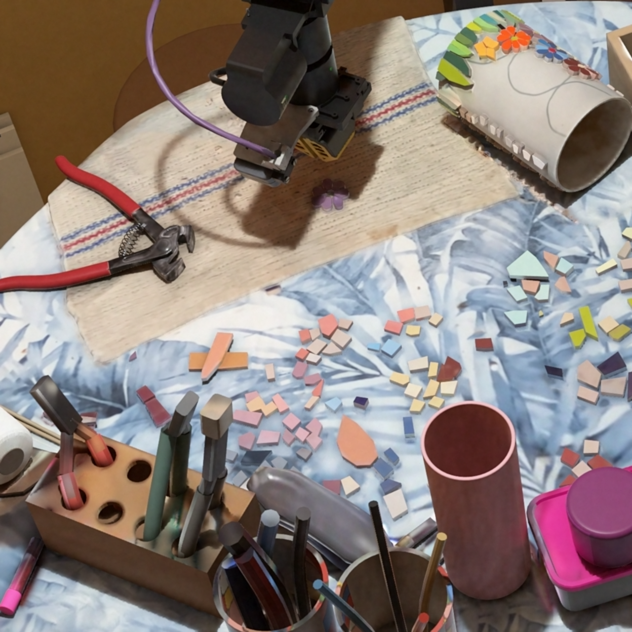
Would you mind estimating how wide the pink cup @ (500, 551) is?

Around 0.07 metres.

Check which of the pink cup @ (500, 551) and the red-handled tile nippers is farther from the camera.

The red-handled tile nippers.

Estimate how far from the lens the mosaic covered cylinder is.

Around 2.18 metres.

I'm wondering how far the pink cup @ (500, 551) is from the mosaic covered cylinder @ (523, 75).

Around 0.49 metres.

